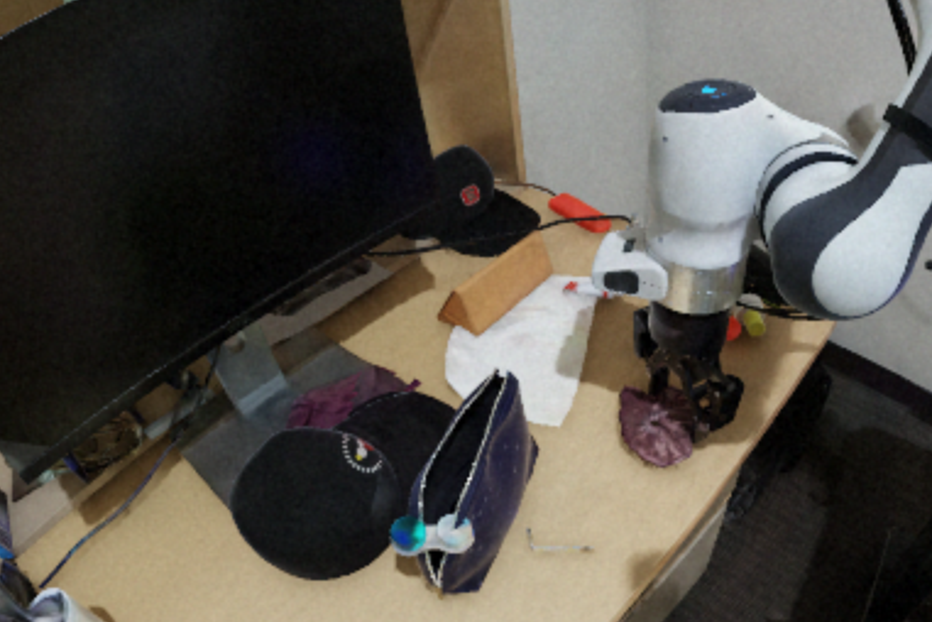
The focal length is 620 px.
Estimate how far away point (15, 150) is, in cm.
33.0
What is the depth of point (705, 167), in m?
0.397
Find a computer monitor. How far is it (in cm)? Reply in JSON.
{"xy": [228, 67], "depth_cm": 43.2}
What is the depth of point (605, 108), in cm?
148.5
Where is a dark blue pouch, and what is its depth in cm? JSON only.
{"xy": [473, 517], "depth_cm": 48.8}
